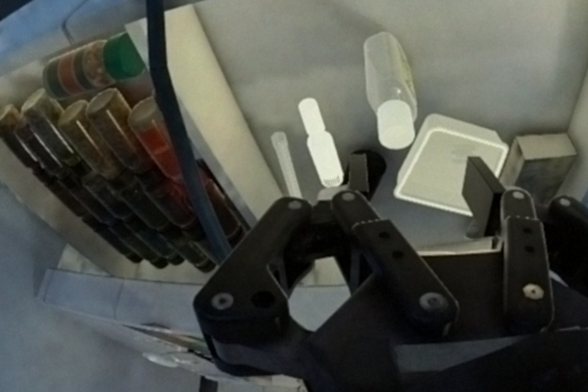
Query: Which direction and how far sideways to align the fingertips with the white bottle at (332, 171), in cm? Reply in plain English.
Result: Roughly 4.9cm left for the white bottle at (332, 171).
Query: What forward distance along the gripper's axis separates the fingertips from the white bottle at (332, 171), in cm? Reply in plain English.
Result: 16.7cm more.
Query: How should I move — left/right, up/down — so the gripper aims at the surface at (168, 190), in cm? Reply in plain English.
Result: Correction is 24.0cm left and 11.6cm down.
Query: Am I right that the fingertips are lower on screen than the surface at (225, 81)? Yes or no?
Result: Yes.
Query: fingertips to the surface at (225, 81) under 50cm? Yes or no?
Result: yes
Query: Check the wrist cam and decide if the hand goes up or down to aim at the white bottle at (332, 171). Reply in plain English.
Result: Go down to aim at the white bottle at (332, 171).
